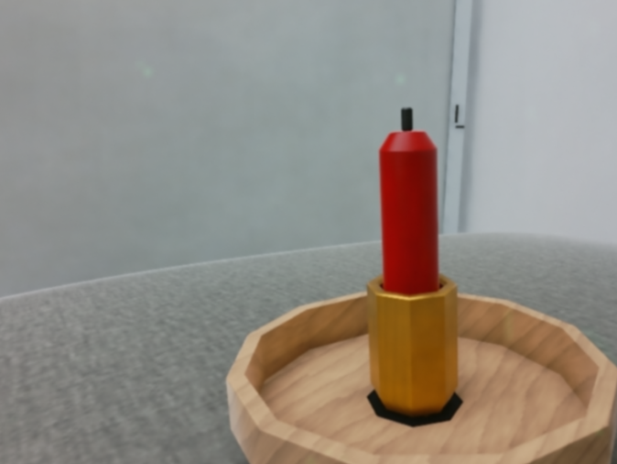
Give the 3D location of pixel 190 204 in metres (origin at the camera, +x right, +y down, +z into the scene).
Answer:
(-0.129, -0.030, 0.573)

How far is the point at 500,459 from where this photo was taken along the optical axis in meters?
0.065

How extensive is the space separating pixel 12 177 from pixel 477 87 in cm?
58.7

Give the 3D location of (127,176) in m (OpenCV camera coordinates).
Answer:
(-0.185, -0.058, 0.538)

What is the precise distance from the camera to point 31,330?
18.5 centimetres

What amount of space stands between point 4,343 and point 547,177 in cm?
62.2

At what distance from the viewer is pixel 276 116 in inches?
23.50

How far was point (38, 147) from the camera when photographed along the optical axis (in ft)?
1.632

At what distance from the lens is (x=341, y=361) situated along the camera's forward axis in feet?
0.377

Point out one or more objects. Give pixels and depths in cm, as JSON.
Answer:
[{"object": "socket", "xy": [417, 340], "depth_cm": 8.7}, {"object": "candle", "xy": [416, 202], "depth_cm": 8.5}, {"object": "pale dish", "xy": [312, 416], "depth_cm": 9.5}]

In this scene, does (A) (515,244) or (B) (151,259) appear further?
(B) (151,259)

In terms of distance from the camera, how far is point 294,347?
0.383ft

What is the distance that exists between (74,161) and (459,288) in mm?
436

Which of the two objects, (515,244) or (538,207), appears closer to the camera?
(515,244)

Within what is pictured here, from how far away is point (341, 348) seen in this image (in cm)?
12.1

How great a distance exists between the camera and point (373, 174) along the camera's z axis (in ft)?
2.205

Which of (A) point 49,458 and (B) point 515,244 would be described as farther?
(B) point 515,244

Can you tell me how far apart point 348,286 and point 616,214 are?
1.613 ft
